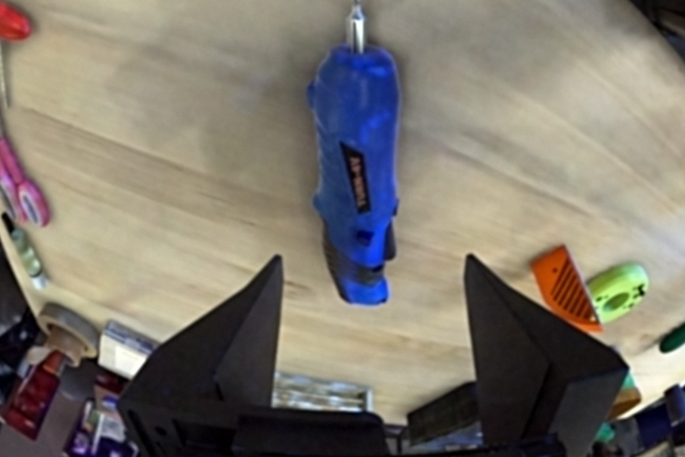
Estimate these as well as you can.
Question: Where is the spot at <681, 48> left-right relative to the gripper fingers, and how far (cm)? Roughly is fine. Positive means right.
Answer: +22

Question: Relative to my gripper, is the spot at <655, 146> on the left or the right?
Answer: right

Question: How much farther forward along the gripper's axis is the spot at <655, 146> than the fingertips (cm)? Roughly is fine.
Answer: 11

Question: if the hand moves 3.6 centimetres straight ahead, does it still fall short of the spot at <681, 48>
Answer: yes

